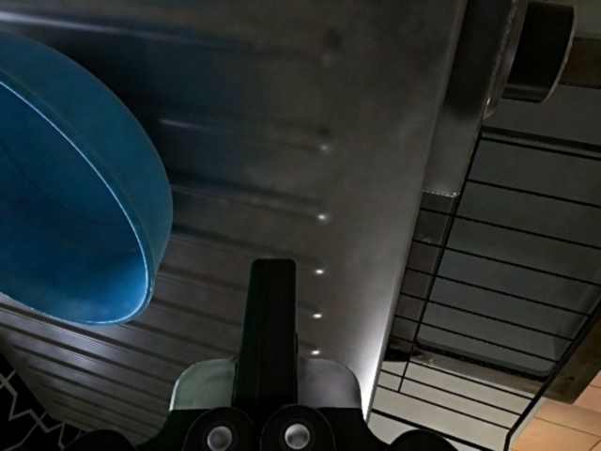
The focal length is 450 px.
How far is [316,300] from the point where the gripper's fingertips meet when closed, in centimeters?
7.7

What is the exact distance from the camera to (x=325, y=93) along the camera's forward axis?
0.128 m

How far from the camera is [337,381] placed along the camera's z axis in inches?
3.33

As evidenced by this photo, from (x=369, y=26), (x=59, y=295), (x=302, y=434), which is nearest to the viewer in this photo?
(x=302, y=434)

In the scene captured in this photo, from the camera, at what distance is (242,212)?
170mm

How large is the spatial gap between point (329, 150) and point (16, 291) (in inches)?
5.75

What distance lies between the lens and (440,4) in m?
0.104

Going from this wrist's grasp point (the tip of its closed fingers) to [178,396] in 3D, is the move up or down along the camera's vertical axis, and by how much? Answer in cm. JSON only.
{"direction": "down", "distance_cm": 1.7}

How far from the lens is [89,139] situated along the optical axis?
0.389 feet

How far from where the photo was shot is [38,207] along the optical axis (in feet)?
0.647

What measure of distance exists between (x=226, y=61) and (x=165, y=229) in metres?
0.059

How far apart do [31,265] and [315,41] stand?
156 millimetres

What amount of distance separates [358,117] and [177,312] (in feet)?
0.490

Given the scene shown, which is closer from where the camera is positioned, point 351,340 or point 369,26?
point 369,26

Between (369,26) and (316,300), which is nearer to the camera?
(369,26)

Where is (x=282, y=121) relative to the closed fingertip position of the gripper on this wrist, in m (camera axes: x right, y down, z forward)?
(0.001, -0.046, 0.023)

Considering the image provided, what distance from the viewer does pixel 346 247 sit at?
16.4cm

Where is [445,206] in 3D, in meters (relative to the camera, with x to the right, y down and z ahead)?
(0.115, -0.015, 0.354)

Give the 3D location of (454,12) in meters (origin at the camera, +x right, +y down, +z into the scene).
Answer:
(0.036, -0.050, 0.104)

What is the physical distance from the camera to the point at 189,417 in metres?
0.080

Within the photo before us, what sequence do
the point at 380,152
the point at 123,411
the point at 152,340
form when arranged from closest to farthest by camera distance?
the point at 380,152
the point at 152,340
the point at 123,411

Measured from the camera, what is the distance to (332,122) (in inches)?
5.22

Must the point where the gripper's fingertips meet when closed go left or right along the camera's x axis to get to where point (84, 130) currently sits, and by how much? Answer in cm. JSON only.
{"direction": "left", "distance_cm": 5.1}

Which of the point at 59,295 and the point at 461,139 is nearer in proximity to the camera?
the point at 461,139

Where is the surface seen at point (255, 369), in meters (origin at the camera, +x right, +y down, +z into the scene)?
(-0.008, 0.027, 0.084)

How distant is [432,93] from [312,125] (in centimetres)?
3.6

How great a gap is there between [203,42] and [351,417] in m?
0.107
